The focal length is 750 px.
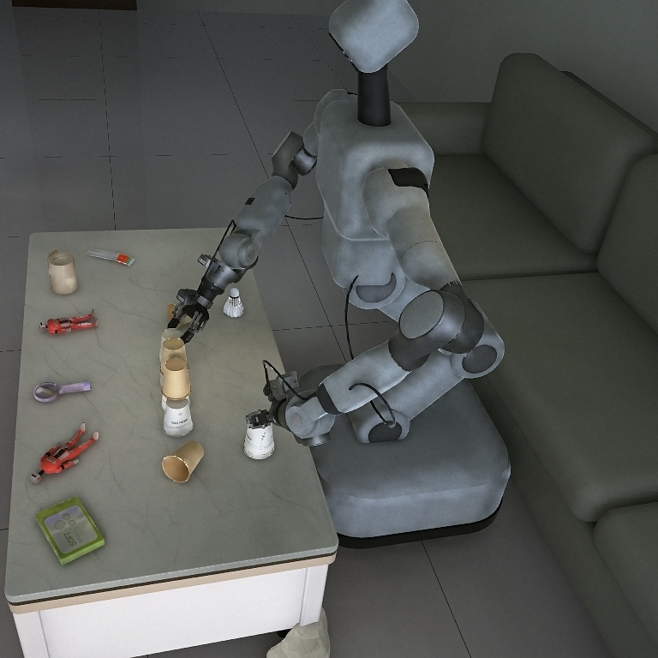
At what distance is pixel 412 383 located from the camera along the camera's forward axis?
2.073 m

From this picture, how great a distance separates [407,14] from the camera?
1445 millimetres

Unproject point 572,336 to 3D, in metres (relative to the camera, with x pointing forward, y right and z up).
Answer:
(2.385, 0.771, -0.023)

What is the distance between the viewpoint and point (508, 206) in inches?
120.60

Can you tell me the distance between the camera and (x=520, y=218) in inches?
117.71

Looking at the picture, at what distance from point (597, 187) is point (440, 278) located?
154.2 centimetres

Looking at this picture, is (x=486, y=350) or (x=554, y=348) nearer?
(x=486, y=350)

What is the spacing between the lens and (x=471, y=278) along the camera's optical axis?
2661 millimetres

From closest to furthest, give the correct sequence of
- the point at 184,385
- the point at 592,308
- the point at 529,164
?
the point at 184,385 < the point at 592,308 < the point at 529,164

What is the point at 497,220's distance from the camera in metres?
2.958

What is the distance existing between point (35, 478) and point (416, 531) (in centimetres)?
102.9

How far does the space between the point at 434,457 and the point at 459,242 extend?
981mm

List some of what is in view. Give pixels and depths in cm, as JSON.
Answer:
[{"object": "brown cup", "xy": [181, 389], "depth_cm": 181.7}, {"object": "white cup", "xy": [175, 417], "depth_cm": 181.4}, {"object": "green box", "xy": [74, 533], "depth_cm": 157.1}]

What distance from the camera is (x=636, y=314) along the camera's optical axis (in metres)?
2.521

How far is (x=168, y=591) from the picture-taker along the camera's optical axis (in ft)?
5.283

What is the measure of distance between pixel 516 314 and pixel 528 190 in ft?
2.662

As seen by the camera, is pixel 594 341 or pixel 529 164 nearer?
pixel 594 341

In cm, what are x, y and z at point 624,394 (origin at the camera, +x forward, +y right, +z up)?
(218.0, 85.3, -18.9)
